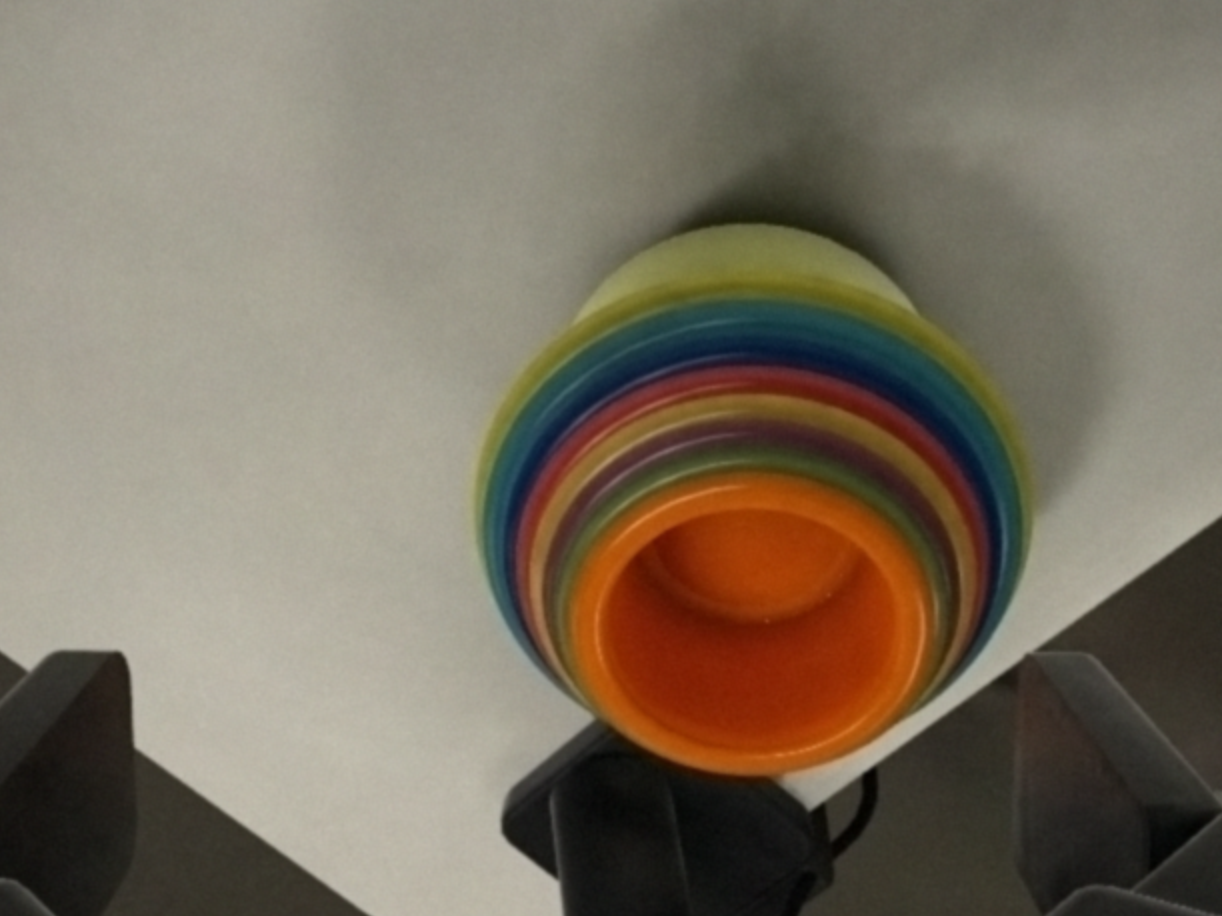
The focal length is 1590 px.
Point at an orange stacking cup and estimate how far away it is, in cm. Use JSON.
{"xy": [697, 597], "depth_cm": 25.2}
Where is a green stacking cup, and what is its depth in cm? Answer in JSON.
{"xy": [935, 571], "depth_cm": 21.6}
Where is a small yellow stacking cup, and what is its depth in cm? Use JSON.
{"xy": [967, 563], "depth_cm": 22.4}
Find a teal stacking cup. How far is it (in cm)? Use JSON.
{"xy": [777, 317], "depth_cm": 22.2}
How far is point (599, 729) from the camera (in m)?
0.315
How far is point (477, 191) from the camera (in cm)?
27.2
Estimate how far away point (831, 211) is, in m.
0.269
